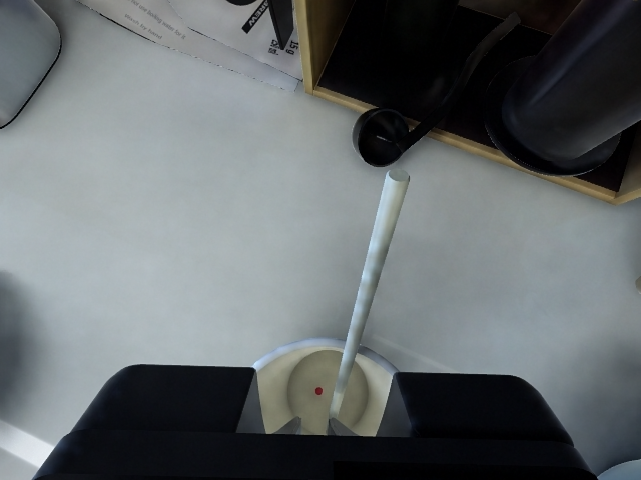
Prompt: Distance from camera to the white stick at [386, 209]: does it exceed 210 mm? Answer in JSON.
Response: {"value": false}

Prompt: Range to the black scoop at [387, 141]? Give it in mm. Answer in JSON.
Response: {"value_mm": 285}

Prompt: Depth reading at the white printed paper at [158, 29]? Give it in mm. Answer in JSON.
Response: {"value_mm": 312}

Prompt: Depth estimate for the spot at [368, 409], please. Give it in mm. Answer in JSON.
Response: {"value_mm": 243}

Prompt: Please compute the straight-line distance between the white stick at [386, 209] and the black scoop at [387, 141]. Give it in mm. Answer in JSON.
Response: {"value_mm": 216}

